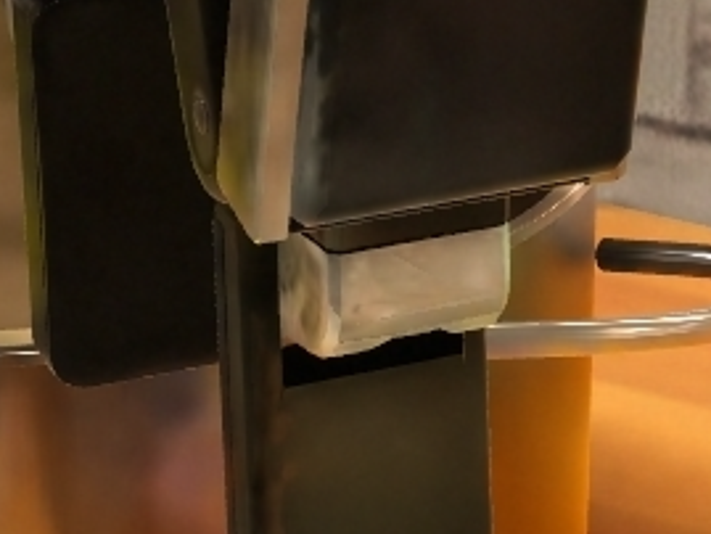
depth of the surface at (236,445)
0.533 meters.
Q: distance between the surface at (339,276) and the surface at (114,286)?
0.071 meters.
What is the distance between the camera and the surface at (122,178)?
0.578 meters.
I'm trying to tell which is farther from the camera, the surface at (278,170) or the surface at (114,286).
The surface at (114,286).
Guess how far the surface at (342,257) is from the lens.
0.513 meters.
